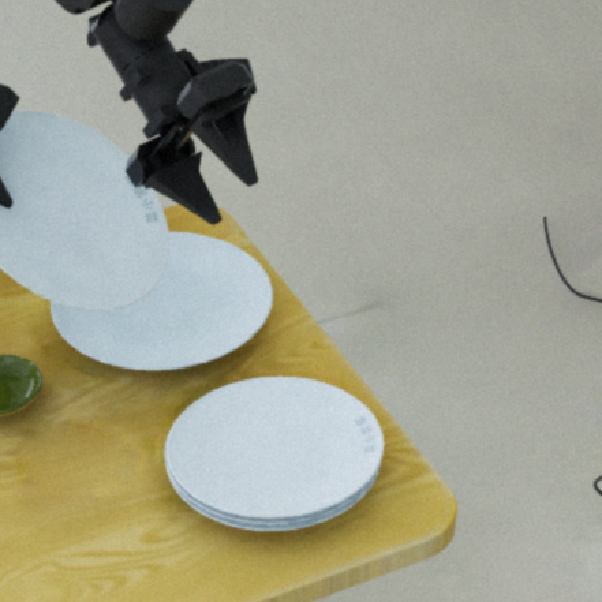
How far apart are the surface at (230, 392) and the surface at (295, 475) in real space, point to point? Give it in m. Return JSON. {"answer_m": 0.13}
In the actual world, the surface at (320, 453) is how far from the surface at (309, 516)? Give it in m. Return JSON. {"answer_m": 0.09}
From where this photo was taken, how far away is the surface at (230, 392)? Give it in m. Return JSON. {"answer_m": 2.01}
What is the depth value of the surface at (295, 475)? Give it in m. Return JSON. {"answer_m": 1.92}
